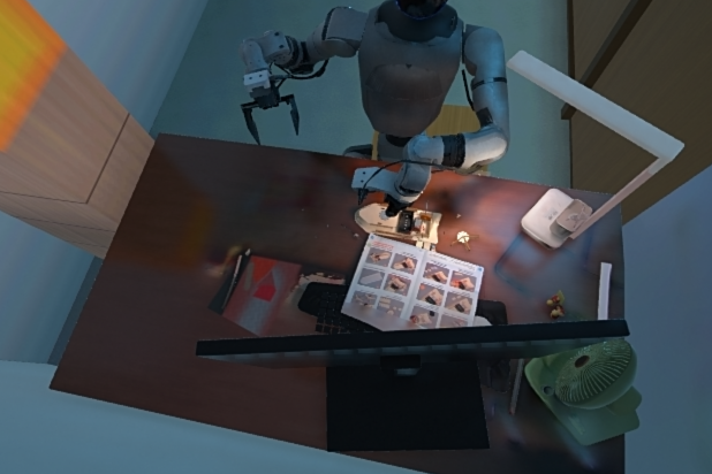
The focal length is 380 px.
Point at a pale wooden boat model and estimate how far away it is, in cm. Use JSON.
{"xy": [424, 223], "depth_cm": 93.6}
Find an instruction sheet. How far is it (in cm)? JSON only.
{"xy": [411, 289], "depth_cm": 85.2}
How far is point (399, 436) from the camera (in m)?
0.75
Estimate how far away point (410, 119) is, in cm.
89.3
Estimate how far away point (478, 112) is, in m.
0.74
